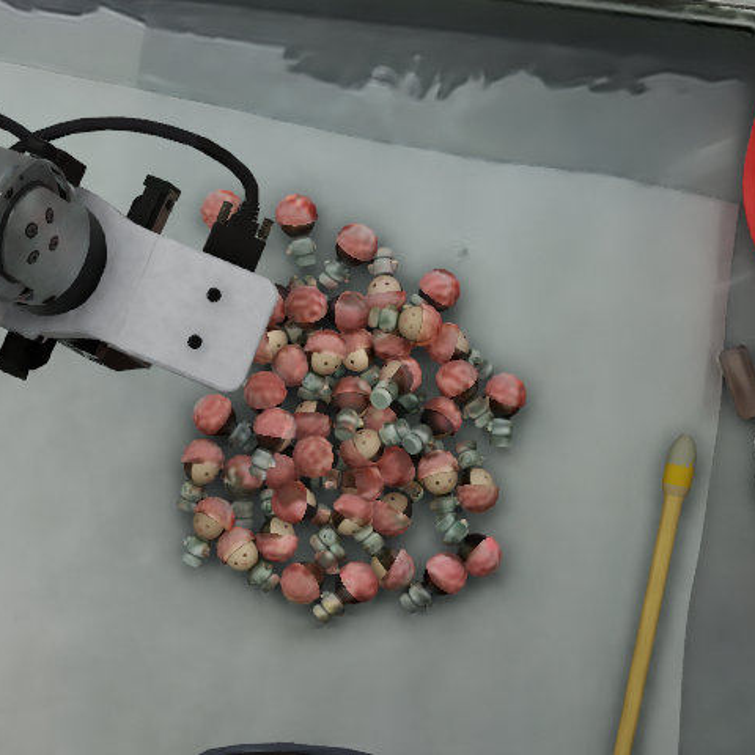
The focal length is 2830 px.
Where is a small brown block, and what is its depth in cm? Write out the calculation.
Position in the image: (730, 364)
Edge pixels: (731, 347), (753, 416)
Span in the image = √((753 - 731)² + (416 - 347)²) = 72 px
Actual span ≈ 3.3 cm
Distance from the camera = focal length · actual span / span in the image = 2830 · 3.3 / 72 = 129.7 cm
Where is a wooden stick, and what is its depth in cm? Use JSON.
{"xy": [681, 472], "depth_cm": 126.9}
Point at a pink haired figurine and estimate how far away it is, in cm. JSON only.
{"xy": [220, 414], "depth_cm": 127.6}
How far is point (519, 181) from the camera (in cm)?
130.3
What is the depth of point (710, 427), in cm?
128.6
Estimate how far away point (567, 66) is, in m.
1.310
